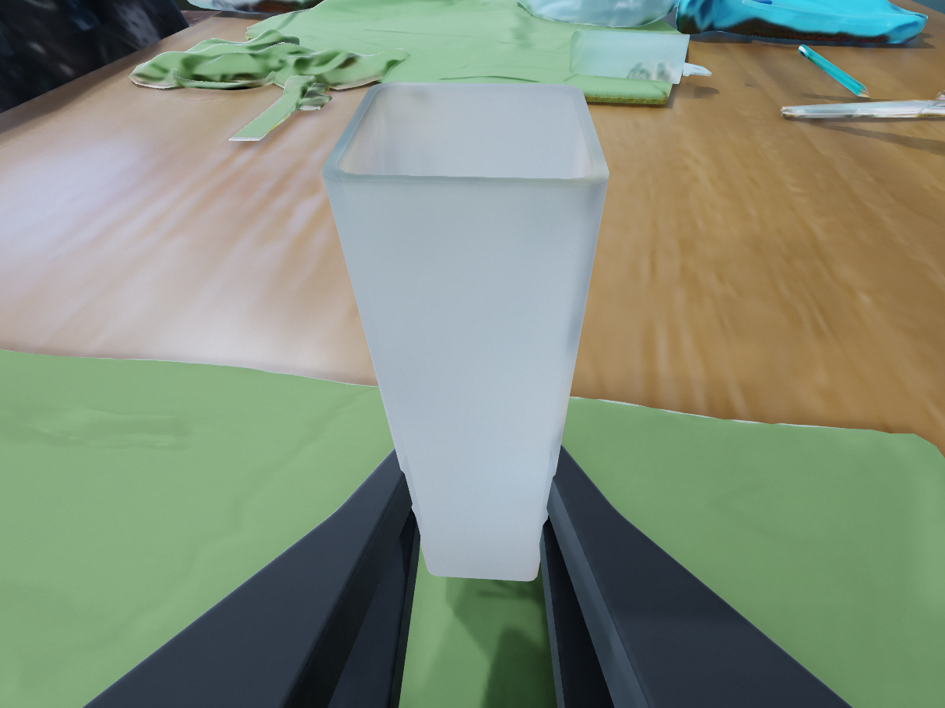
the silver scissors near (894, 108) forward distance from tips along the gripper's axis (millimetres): 305
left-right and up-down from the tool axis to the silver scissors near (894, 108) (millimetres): right 295; up 41
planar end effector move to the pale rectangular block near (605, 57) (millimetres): right 97; up 72
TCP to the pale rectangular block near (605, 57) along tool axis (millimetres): 373
